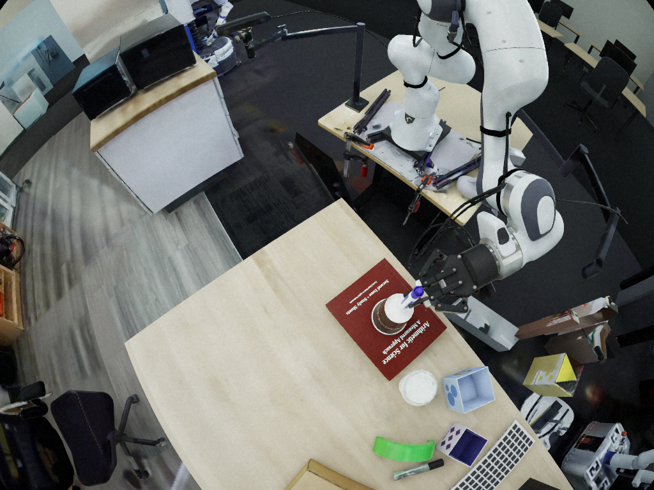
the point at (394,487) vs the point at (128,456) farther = The point at (128,456).
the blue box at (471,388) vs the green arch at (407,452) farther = The blue box.
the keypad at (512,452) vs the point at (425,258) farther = The point at (425,258).
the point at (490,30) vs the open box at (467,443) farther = The open box at (467,443).
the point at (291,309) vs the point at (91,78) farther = The point at (91,78).
